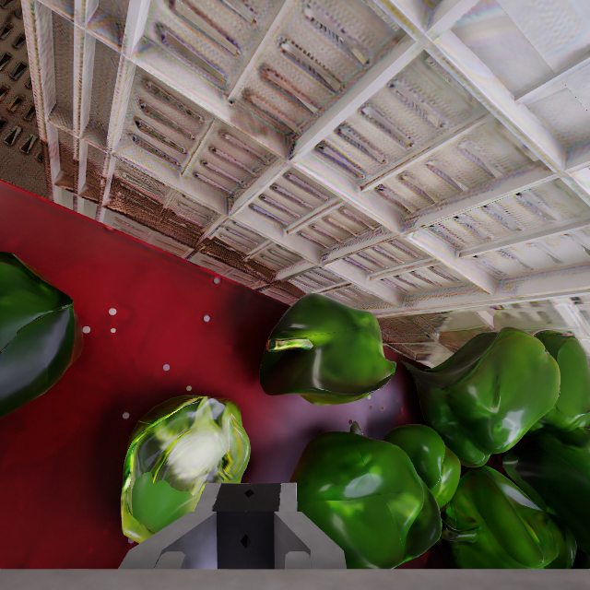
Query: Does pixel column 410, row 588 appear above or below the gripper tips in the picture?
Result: Below
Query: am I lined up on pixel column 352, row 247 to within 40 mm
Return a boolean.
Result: False
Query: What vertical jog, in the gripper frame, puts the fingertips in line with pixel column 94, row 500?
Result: Down by 50 mm
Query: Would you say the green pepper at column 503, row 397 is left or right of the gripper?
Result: Right
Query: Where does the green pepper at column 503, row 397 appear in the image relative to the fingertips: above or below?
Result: Above
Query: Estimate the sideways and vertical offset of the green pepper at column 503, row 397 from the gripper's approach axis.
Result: Right by 164 mm, down by 16 mm
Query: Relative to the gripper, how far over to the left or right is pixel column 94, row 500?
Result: Left by 96 mm
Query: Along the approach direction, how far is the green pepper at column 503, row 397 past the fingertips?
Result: 150 mm
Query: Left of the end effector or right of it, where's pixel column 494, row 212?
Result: Right
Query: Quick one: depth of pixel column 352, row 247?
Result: 245 mm
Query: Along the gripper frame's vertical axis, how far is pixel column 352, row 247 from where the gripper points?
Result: Up by 90 mm
